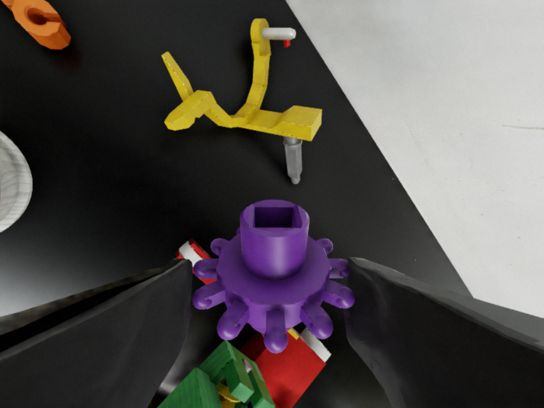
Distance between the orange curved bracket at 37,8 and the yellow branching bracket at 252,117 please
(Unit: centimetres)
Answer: 14.2cm
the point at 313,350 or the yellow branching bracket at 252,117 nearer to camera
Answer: the yellow branching bracket at 252,117
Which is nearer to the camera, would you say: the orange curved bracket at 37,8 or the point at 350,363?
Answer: the orange curved bracket at 37,8
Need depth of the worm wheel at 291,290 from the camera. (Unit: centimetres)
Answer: 5.9cm
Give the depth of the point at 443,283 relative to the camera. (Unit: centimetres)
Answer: 43.3cm
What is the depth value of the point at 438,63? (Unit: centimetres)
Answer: 18.0cm
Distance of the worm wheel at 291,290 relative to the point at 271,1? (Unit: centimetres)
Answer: 25.9cm
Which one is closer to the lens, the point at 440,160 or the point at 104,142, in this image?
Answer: the point at 104,142
